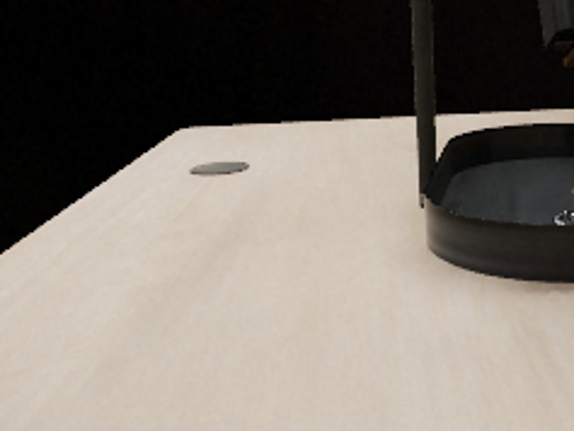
Pixel (x=291, y=238) is more remote from the camera than the black oval tray at (x=502, y=223) by 0.11 meters.
From the look of it, pixel (x=112, y=190) is 0.66 meters from the camera.
Pixel (x=122, y=141) and the black oval tray at (x=502, y=223) are 1.49 meters apart.
